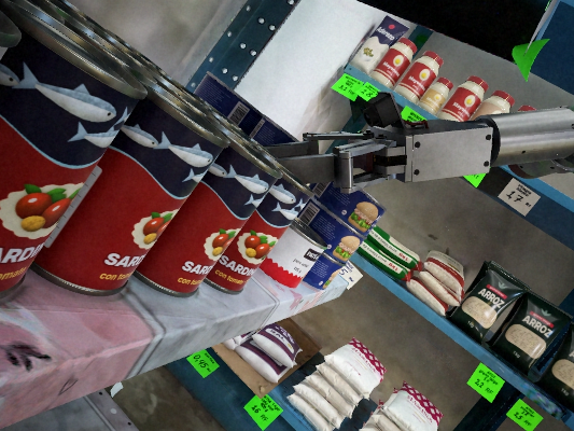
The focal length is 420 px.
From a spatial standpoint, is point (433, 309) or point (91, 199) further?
point (433, 309)

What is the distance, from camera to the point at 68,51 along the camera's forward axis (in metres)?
0.116

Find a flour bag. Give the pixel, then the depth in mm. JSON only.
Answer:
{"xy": [355, 353], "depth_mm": 1139}

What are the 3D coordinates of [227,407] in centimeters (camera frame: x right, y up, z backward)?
(-15.7, -51.2, -113.0)

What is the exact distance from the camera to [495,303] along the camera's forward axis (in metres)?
1.062

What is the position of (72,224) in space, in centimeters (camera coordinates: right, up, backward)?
(-8.5, -0.4, -17.0)

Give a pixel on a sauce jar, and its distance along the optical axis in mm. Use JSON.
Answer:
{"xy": [405, 88], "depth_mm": 1145}

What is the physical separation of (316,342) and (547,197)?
90.0 centimetres

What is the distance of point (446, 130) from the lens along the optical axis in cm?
35.0

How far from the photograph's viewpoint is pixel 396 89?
116.1 centimetres

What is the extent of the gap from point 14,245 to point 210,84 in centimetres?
37.6

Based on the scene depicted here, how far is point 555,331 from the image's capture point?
1031 millimetres

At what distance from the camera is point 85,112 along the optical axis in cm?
12.8

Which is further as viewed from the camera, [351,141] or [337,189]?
[337,189]

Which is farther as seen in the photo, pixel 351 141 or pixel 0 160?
pixel 351 141

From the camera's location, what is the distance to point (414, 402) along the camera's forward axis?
1082 millimetres

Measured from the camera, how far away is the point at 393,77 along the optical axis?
1.179 m

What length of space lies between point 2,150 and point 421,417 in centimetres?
112.3

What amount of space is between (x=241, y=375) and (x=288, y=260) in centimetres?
76.0
